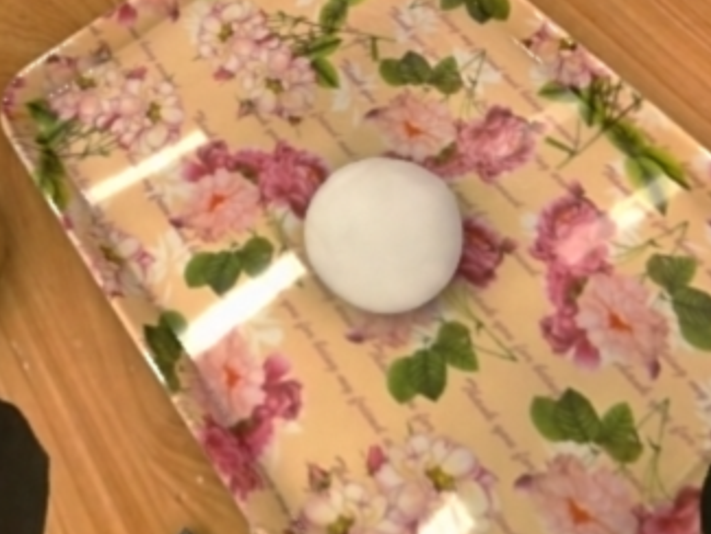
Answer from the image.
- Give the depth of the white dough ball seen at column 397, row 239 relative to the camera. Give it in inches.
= 9.0
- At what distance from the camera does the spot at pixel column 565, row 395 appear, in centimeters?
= 24.8
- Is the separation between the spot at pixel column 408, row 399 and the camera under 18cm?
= nope
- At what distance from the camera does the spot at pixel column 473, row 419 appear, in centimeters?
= 24.6
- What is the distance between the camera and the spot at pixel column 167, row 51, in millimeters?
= 281
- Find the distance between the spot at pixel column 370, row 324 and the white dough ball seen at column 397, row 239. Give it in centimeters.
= 4.0
